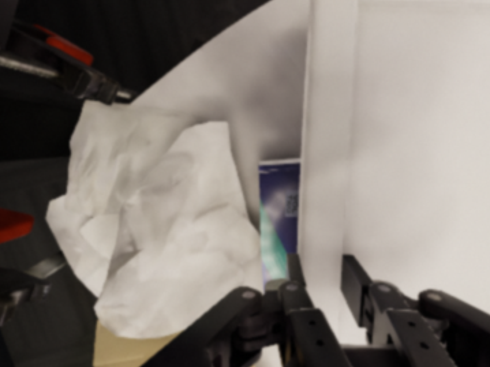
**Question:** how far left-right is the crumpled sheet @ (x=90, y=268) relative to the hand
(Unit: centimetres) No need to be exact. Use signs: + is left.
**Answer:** +23

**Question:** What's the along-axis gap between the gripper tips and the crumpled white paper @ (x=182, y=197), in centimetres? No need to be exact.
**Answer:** 14

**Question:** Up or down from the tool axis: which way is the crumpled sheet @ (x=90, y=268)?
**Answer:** down

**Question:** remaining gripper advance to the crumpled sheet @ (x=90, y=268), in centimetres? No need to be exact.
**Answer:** 14

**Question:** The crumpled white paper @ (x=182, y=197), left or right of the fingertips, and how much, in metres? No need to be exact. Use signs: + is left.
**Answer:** +0.12

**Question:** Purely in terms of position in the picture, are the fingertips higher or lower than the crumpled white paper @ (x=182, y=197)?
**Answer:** lower

